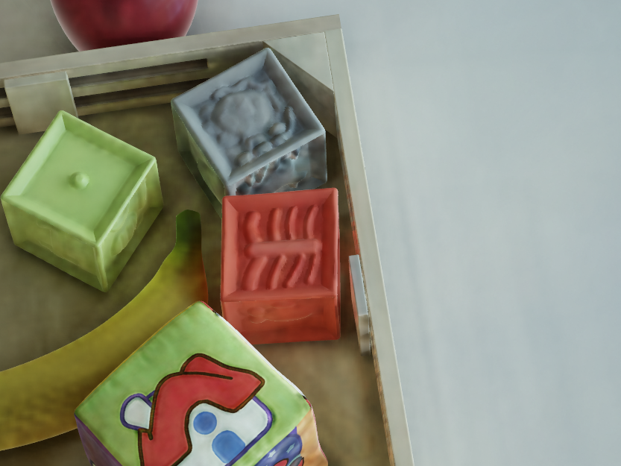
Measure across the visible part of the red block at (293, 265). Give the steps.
Real size ≈ 5.4 cm
Endpoints: (220, 267), (339, 265)
Size in the image = √((339 - 220)² + (267 - 265)²) = 119 px
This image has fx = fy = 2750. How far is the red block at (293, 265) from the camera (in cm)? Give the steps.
Depth = focal length × real size / size in the image = 2750 × 5.4 / 119 = 124.8 cm
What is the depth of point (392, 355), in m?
1.240
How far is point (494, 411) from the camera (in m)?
1.283
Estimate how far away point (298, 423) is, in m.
1.200
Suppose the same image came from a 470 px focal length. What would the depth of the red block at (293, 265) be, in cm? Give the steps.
Depth = focal length × real size / size in the image = 470 × 5.4 / 119 = 21.3 cm
